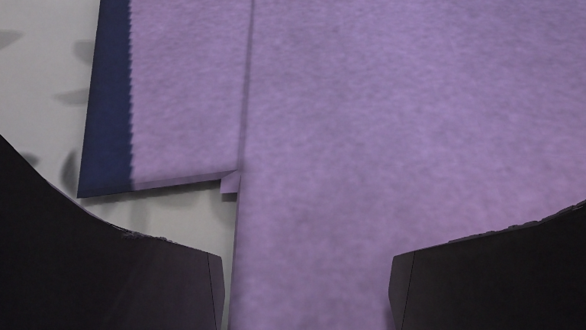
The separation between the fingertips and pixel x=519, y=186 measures 2.8in.
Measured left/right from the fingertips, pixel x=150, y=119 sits 2.1in to the left.
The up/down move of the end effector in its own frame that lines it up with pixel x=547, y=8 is 1.3in up.
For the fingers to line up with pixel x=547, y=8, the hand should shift 3.8in to the right.
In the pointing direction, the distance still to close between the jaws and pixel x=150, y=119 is 2.7in.
